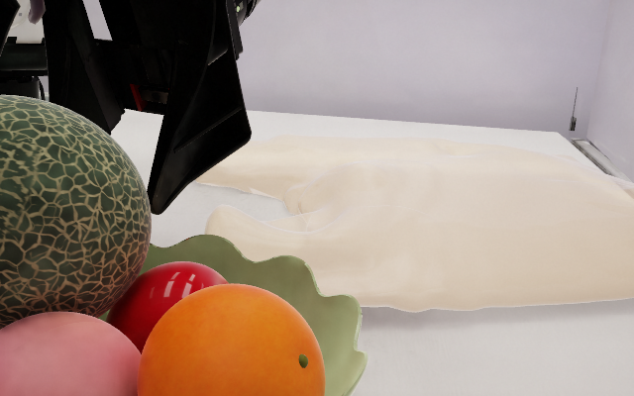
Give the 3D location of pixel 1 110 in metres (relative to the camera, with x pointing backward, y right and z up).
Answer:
(-0.302, -0.132, 0.037)

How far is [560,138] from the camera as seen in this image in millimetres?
1093

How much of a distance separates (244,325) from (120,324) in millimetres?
91

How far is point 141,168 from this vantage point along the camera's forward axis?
80.6 cm

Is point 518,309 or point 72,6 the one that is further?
point 518,309

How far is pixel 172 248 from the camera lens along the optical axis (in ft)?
1.399

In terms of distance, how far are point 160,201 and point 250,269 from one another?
66mm

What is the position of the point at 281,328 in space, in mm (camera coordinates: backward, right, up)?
(-272, -13, -49)

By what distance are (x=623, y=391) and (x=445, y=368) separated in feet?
0.335

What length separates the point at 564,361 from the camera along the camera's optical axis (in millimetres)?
448

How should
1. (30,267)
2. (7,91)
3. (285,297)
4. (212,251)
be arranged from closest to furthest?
(30,267) < (285,297) < (212,251) < (7,91)

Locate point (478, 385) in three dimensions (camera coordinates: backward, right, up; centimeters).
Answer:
(-41.6, 9.3, -10.8)

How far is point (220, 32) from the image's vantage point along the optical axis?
1.259ft

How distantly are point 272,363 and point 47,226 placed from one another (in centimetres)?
10.7

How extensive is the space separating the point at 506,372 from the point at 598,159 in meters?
0.670

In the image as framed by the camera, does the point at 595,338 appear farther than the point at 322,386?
Yes

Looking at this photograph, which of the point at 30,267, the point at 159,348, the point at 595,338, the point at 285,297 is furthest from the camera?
the point at 595,338

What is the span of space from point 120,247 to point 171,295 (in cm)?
3.3

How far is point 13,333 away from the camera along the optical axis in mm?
280

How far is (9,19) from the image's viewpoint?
242 mm

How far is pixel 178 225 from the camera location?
641 mm

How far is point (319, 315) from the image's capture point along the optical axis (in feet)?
1.228

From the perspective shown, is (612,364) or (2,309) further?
(612,364)
